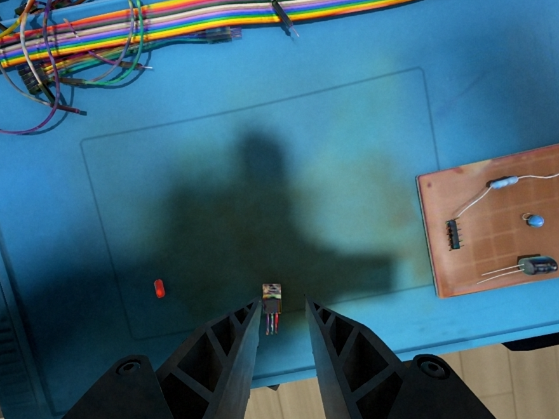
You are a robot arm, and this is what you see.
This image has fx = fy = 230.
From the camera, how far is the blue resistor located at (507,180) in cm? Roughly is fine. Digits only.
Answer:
12
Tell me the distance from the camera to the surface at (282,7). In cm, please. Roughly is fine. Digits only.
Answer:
11
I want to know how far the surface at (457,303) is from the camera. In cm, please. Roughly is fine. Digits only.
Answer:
14
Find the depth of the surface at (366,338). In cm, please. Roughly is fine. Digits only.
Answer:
7
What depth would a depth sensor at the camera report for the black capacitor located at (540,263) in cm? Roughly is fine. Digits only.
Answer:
12
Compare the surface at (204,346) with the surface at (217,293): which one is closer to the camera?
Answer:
surface at (204,346)
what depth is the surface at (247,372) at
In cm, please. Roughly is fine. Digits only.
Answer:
8
